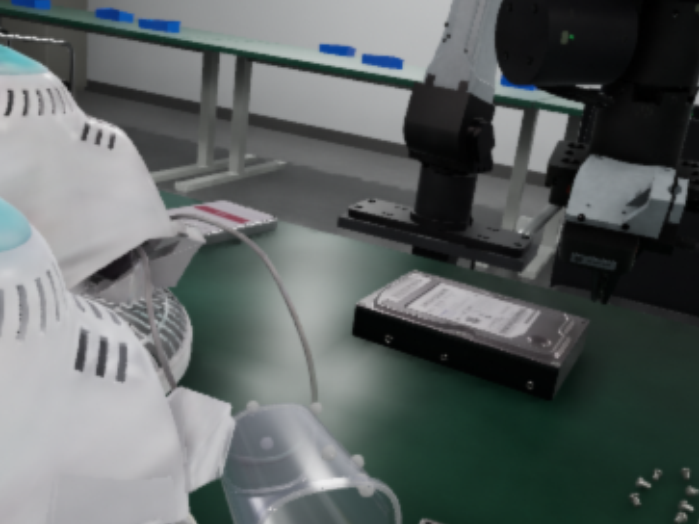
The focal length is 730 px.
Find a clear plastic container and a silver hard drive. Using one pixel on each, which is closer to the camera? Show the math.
Clear plastic container: pixel (307, 519), depth ≈ 31.6 cm
Silver hard drive: pixel (428, 311), depth ≈ 50.7 cm
Comparison: 31.6 < 50.7
Answer: clear plastic container
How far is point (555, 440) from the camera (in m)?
0.42
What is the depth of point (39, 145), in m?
0.34
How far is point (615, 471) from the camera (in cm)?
39.6
